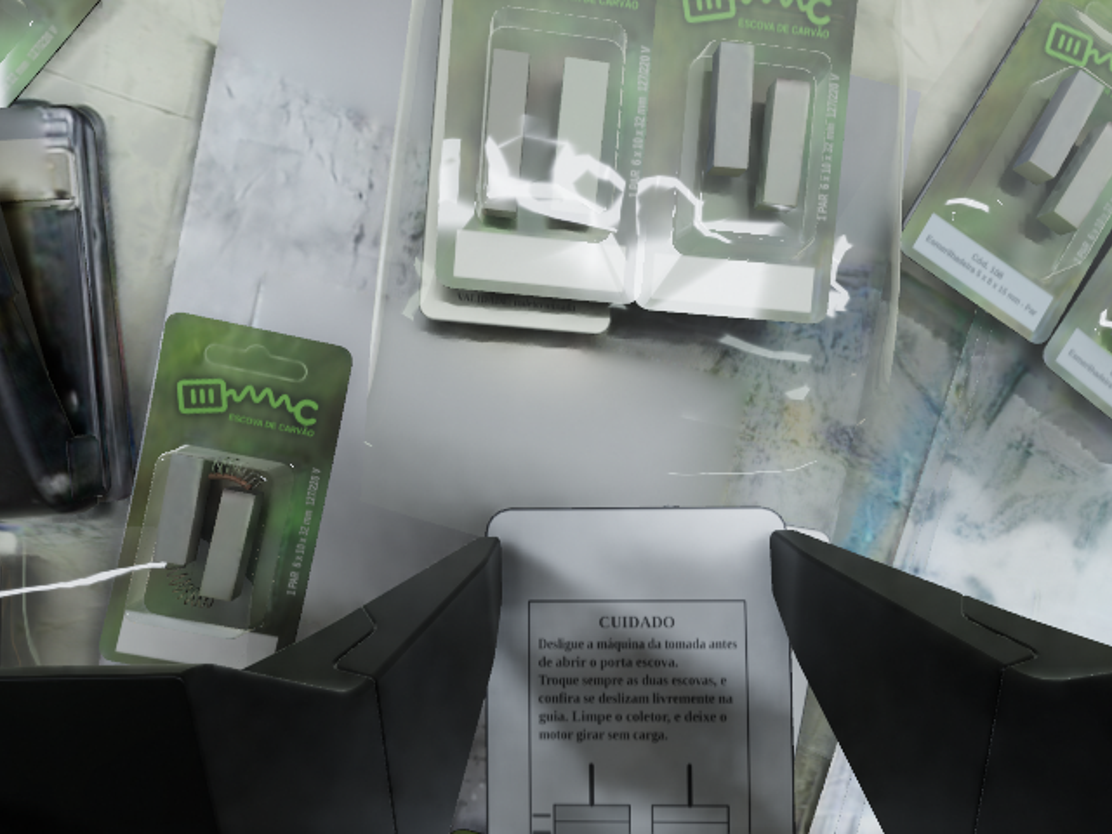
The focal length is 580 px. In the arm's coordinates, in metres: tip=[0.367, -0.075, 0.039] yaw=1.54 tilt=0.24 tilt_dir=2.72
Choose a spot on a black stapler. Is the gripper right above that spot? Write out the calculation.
Black stapler: at (18, 409)
Where the gripper would land: (588, 497)
Gap right in the image ~ -0.143 m
Gap up in the image ~ 0.032 m
Image right, in the arm's axes = (cos(yaw), sin(yaw)) = (cos(1.54), sin(1.54)) = (0.031, 1.000)
Image up, in the arm's axes = (-sin(yaw), cos(yaw)) = (-1.000, 0.031)
Move = gap right * image right + gap up * image up = -0.143 * (0.031, 1.000) + 0.032 * (-1.000, 0.031) = (-0.036, -0.142) m
Goal = tip + move = (0.367, -0.075) + (-0.036, -0.142) = (0.331, -0.217) m
Distance to move = sqrt((-0.036)**2 + (-0.142)**2) = 0.146 m
Lined up (within 0.02 m)? 0.146 >= 0.02, so no
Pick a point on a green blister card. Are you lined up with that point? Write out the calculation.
Green blister card: at (221, 386)
Where the gripper would land: (588, 497)
Gap right in the image ~ -0.108 m
Gap up in the image ~ 0.038 m
Image right, in the arm's axes = (cos(yaw), sin(yaw)) = (cos(1.54), sin(1.54)) = (0.031, 1.000)
Image up, in the arm's axes = (-sin(yaw), cos(yaw)) = (-1.000, 0.031)
Move = gap right * image right + gap up * image up = -0.108 * (0.031, 1.000) + 0.038 * (-1.000, 0.031) = (-0.041, -0.107) m
Goal = tip + move = (0.367, -0.075) + (-0.041, -0.107) = (0.326, -0.182) m
Distance to move = sqrt((-0.041)**2 + (-0.107)**2) = 0.115 m
Lined up (within 0.02 m)? 0.115 >= 0.02, so no
